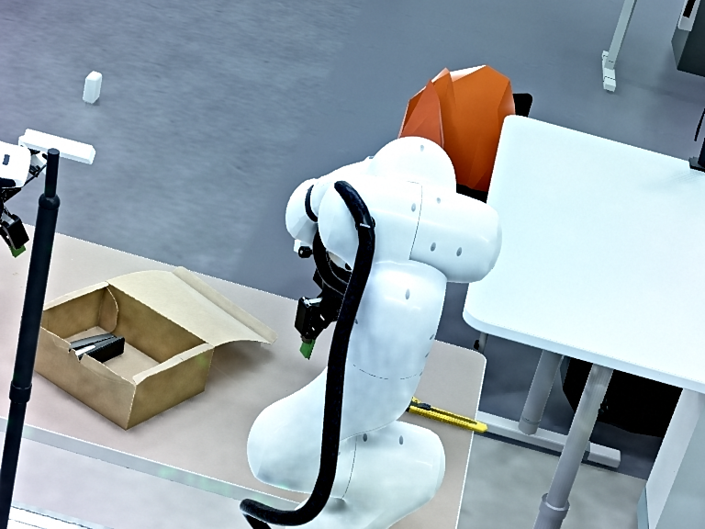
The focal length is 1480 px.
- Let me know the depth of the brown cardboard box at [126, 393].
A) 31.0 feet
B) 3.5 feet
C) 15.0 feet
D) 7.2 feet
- D
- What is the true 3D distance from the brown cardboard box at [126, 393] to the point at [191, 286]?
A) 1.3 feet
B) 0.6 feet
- A
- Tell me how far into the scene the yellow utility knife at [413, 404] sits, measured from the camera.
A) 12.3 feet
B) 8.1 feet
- B
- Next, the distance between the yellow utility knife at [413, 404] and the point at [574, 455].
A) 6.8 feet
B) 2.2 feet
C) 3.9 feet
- B
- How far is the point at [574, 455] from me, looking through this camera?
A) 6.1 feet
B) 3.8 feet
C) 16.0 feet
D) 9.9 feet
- D
